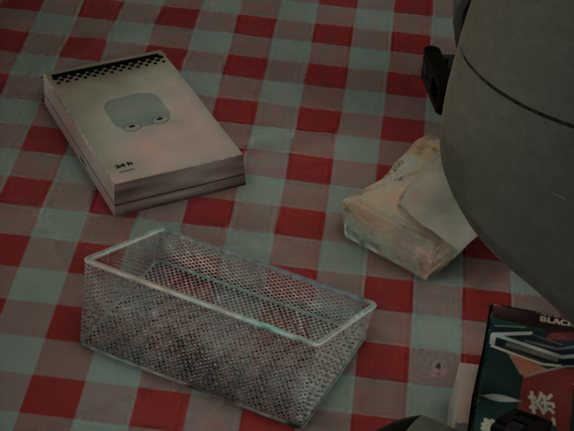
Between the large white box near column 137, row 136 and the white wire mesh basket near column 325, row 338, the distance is 0.35 meters.
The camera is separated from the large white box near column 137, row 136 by 1.31 meters.
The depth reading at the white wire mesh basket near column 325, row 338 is 1.05 meters.
